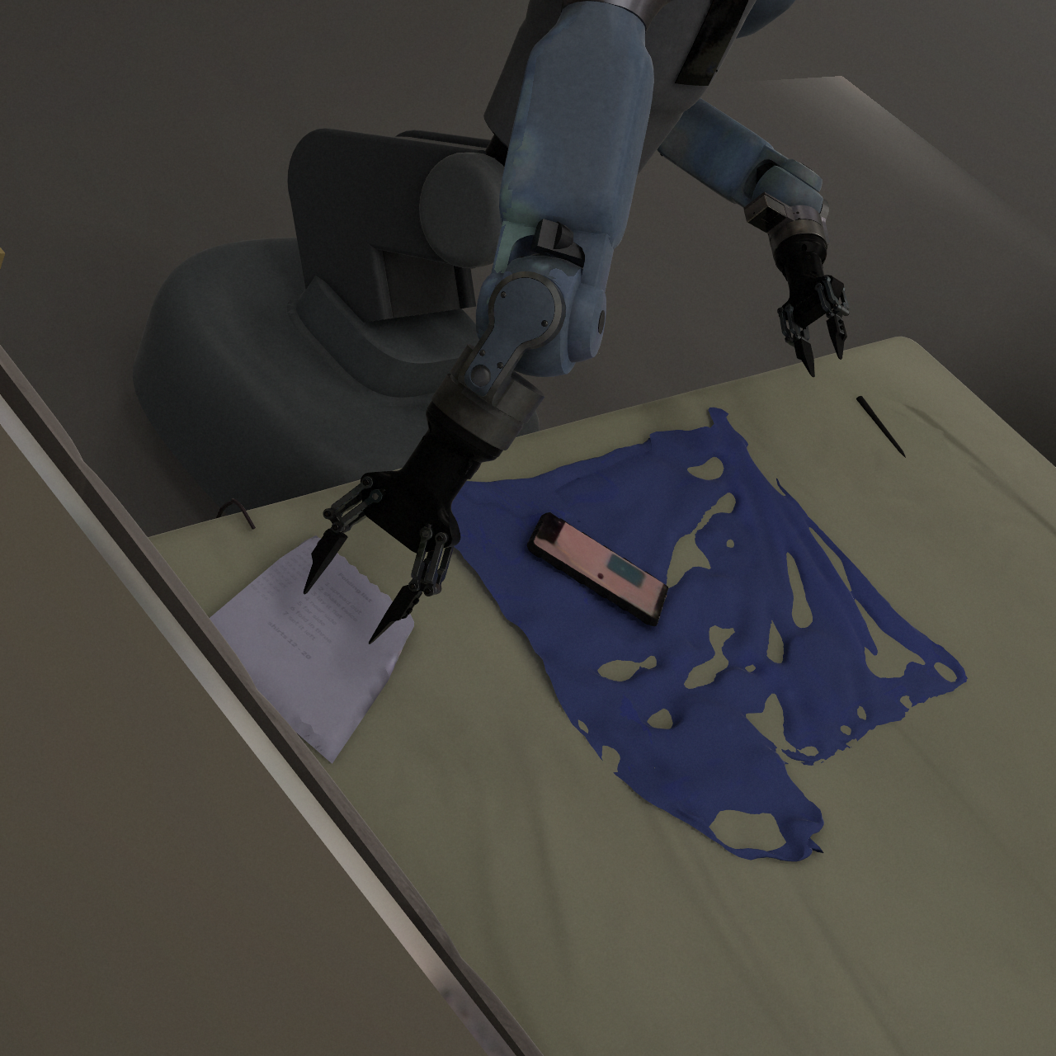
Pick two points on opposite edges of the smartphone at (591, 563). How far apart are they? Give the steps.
Real size ≈ 16.3 cm
Opposite edges: (534, 528), (662, 607)
Apparent size = √((662 − 534)² + (607 − 528)²) = 150 px
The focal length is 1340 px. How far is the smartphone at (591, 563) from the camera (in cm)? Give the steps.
Distance = focal length × real size / apparent size = 1340 × 16.3 / 150 = 145.6 cm
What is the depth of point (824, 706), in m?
1.496
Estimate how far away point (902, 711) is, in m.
1.577
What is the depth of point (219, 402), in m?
1.826
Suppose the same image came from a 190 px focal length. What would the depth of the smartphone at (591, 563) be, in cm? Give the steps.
Distance = focal length × real size / apparent size = 190 × 16.3 / 150 = 20.6 cm
